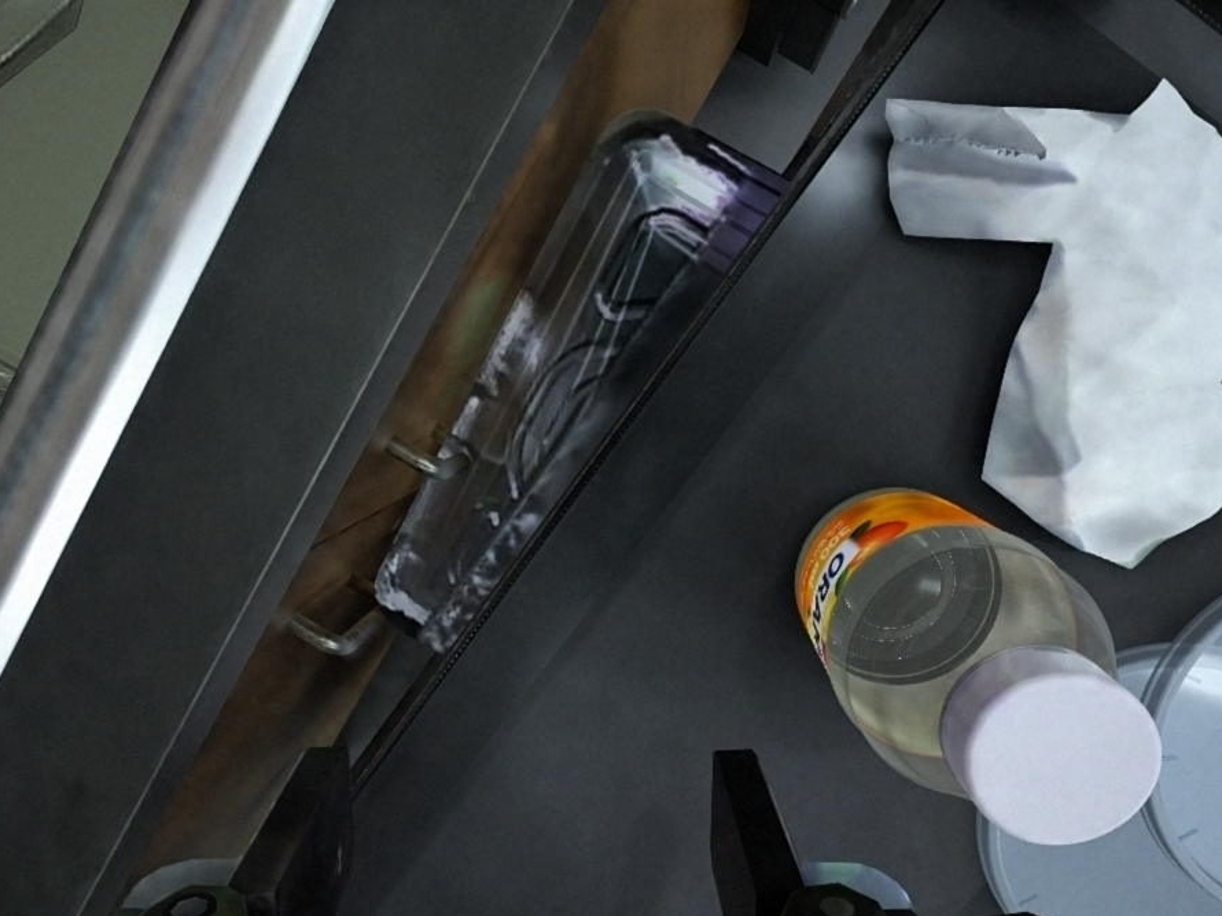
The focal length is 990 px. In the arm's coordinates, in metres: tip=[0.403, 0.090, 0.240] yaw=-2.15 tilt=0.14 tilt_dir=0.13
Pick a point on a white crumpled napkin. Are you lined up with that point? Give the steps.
White crumpled napkin: at (1096, 375)
Where the gripper would land: (601, 571)
Offset right in the picture ≈ 0.141 m
Offset up in the picture ≈ 0.064 m
Picture right, in the arm's axes = (cos(yaw), sin(yaw)) = (cos(-2.15), sin(-2.15)) = (-0.547, -0.837)
Picture up, in the arm's axes = (-sin(yaw), cos(yaw)) = (0.837, -0.547)
Move = offset right · picture right + offset up · picture up = 0.141 · (-0.547, -0.837) + 0.064 · (0.837, -0.547) = (-0.024, -0.153) m
Target = tip + move = (0.403, 0.090) + (-0.024, -0.153) = (0.379, -0.063) m
Length of the move = √((-0.024)² + (-0.153)²) = 0.155 m
Lined up (within 0.02 m)? 0.155 ≥ 0.02, so no
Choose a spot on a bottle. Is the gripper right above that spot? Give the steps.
Bottle: at (942, 600)
Where the gripper would land: (601, 571)
Offset right in the picture ≈ 0.079 m
Offset up in the picture ≈ 0.020 m (measured in the arm's xy plane; from this camera angle, the point appears below the landing spot)
Picture right, in the arm's axes = (cos(yaw), sin(yaw)) = (cos(-2.15), sin(-2.15)) = (-0.547, -0.837)
Picture up, in the arm's axes = (-sin(yaw), cos(yaw)) = (0.837, -0.547)
Move = offset right · picture right + offset up · picture up = 0.079 · (-0.547, -0.837) + 0.020 · (0.837, -0.547) = (-0.026, -0.077) m
Target = tip + move = (0.403, 0.090) + (-0.026, -0.077) = (0.377, 0.013) m
Length of the move = √((-0.026)² + (-0.077)²) = 0.081 m
Lined up (within 0.02 m)? 0.081 ≥ 0.02, so no
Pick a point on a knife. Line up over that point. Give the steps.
Knife: at (2, 32)
Where the gripper would land: (601, 571)
Offset right in the picture ≈ -0.240 m
Offset up in the picture ≈ 0.194 m
Picture right, in the arm's axes = (cos(yaw), sin(yaw)) = (cos(-2.15), sin(-2.15)) = (-0.547, -0.837)
Picture up, in the arm's axes = (-sin(yaw), cos(yaw)) = (0.837, -0.547)
Move = offset right · picture right + offset up · picture up = -0.240 · (-0.547, -0.837) + 0.194 · (0.837, -0.547) = (0.294, 0.095) m
Target = tip + move = (0.403, 0.090) + (0.294, 0.095) = (0.697, 0.185) m
Length of the move = √(0.294² + 0.095²) = 0.309 m
Lined up before the move (within 0.02 m)? 0.309 ≥ 0.02, so no
